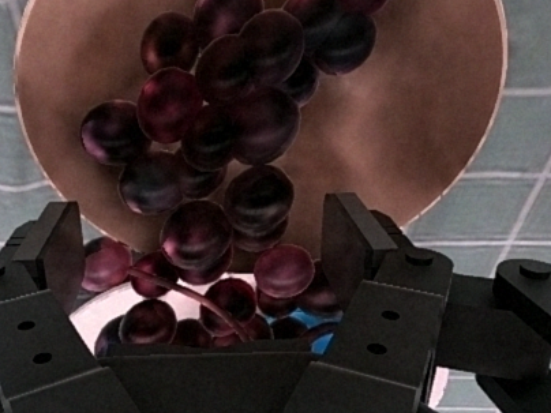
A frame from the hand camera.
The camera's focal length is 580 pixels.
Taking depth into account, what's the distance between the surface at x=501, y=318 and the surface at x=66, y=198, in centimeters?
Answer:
Approximately 11.2 centimetres.
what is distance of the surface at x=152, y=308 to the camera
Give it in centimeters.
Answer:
Approximately 16.4 centimetres.
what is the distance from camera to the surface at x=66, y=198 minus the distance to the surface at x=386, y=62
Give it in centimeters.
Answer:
Approximately -2.4 centimetres.
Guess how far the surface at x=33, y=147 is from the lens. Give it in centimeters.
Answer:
Approximately 14.4 centimetres.
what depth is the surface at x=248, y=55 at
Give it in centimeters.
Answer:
Approximately 14.6 centimetres.
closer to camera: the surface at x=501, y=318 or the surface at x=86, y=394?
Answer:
The surface at x=86, y=394.
